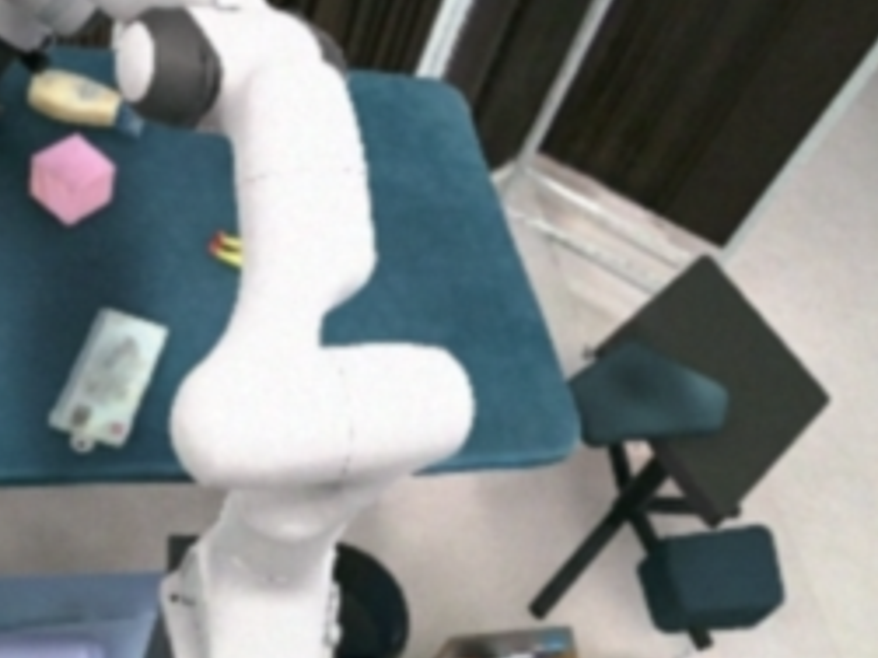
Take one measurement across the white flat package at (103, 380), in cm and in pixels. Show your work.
Real size ≈ 8.9 cm
Endpoints: (73, 366), (142, 398)
Size in the image = √((142 − 73)² + (398 − 366)²) = 76 px
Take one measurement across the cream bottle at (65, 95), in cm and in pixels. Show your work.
Real size ≈ 11.3 cm
Endpoints: (30, 87), (114, 108)
Size in the image = √((114 − 30)² + (108 − 87)²) = 87 px
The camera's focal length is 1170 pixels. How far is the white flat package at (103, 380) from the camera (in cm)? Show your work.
Distance = focal length × real size ÷ size in the image = 1170 × 8.9 ÷ 76 = 137.0 cm
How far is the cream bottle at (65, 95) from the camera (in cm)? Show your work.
Distance = focal length × real size ÷ size in the image = 1170 × 11.3 ÷ 87 = 152.0 cm
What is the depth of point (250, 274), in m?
0.949
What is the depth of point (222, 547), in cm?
109.9
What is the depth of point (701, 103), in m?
2.454
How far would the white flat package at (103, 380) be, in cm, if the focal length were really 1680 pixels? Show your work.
Distance = focal length × real size ÷ size in the image = 1680 × 8.9 ÷ 76 = 196.7 cm
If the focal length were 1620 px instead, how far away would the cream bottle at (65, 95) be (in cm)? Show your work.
Distance = focal length × real size ÷ size in the image = 1620 × 11.3 ÷ 87 = 210.4 cm
